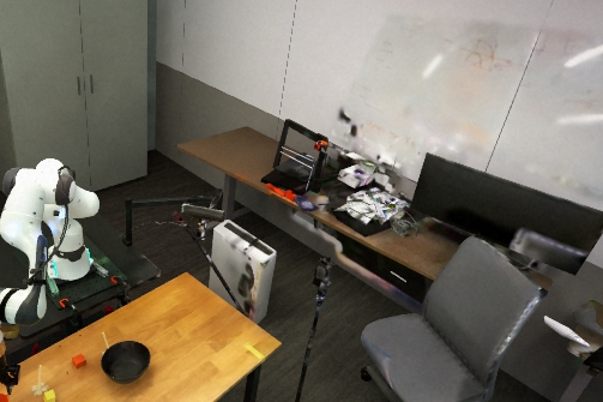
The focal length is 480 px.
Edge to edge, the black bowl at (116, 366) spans 0.17 meters.
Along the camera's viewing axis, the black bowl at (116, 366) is 1.75 meters out.
